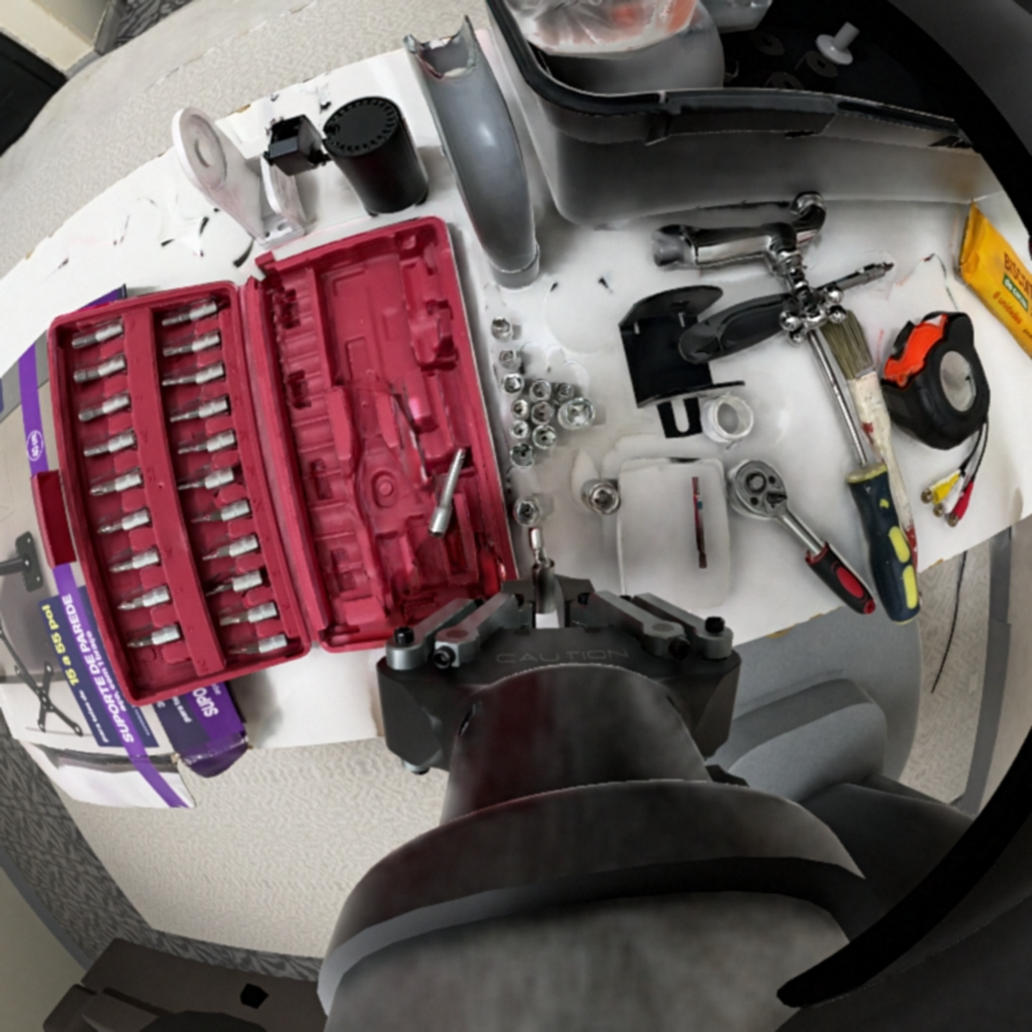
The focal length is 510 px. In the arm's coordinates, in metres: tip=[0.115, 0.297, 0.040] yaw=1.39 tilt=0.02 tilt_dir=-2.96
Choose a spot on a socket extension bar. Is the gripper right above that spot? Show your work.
Socket extension bar: pixel (436, 524)
Where the gripper would land: (539, 554)
Error right in the image ≈ -0.055 m
Error up in the image ≈ 0.022 m
Image right, in the arm's axes = (cos(yaw), sin(yaw)) = (cos(1.39), sin(1.39)) = (0.180, 0.984)
Image up, in the arm's axes = (-sin(yaw), cos(yaw)) = (-0.984, 0.180)
Move = error right * image right + error up * image up = -0.055 * (0.180, 0.984) + 0.022 * (-0.984, 0.180) = (-0.032, -0.050) m
Goal = tip + move = (0.115, 0.297) + (-0.032, -0.050) = (0.083, 0.247) m
Length of the move = sqrt((-0.032)^2 + (-0.050)^2) = 0.059 m
Lined up (within 0.02 m)? 0.059 >= 0.02, so no
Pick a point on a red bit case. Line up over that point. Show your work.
Red bit case: pixel (255, 546)
Where the gripper would land: (539, 554)
Error right in the image ≈ -0.163 m
Error up in the image ≈ 0.013 m
Image right, in the arm's axes = (cos(yaw), sin(yaw)) = (cos(1.39), sin(1.39)) = (0.180, 0.984)
Image up, in the arm's axes = (-sin(yaw), cos(yaw)) = (-0.984, 0.180)
Move = error right * image right + error up * image up = -0.163 * (0.180, 0.984) + 0.013 * (-0.984, 0.180) = (-0.042, -0.158) m
Goal = tip + move = (0.115, 0.297) + (-0.042, -0.158) = (0.073, 0.139) m
Length of the move = sqrt((-0.042)^2 + (-0.158)^2) = 0.163 m
Already lined up (within 0.02 m)? 0.163 >= 0.02, so no
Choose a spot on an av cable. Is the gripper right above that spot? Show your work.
Av cable: pixel (949, 496)
Where the gripper would land: (539, 554)
Error right in the image ≈ 0.301 m
Error up in the image ≈ 0.031 m
Image right, in the arm's axes = (cos(yaw), sin(yaw)) = (cos(1.39), sin(1.39)) = (0.180, 0.984)
Image up, in the arm's axes = (-sin(yaw), cos(yaw)) = (-0.984, 0.180)
Move = error right * image right + error up * image up = 0.301 * (0.180, 0.984) + 0.031 * (-0.984, 0.180) = (0.024, 0.302) m
Goal = tip + move = (0.115, 0.297) + (0.024, 0.302) = (0.139, 0.599) m
Length of the move = sqrt(0.024^2 + 0.302^2) = 0.303 m
Lined up (within 0.02 m)? 0.303 >= 0.02, so no
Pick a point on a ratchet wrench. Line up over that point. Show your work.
Ratchet wrench: pixel (742, 485)
Where the gripper would land: (539, 554)
Error right in the image ≈ 0.115 m
Error up in the image ≈ 0.039 m
Image right, in the arm's axes = (cos(yaw), sin(yaw)) = (cos(1.39), sin(1.39)) = (0.180, 0.984)
Image up, in the arm's axes = (-sin(yaw), cos(yaw)) = (-0.984, 0.180)
Move = error right * image right + error up * image up = 0.115 * (0.180, 0.984) + 0.039 * (-0.984, 0.180) = (-0.018, 0.120) m
Goal = tip + move = (0.115, 0.297) + (-0.018, 0.120) = (0.097, 0.417) m
Length of the move = sqrt((-0.018)^2 + 0.120^2) = 0.121 m
Already lined up (within 0.02 m)? 0.121 >= 0.02, so no
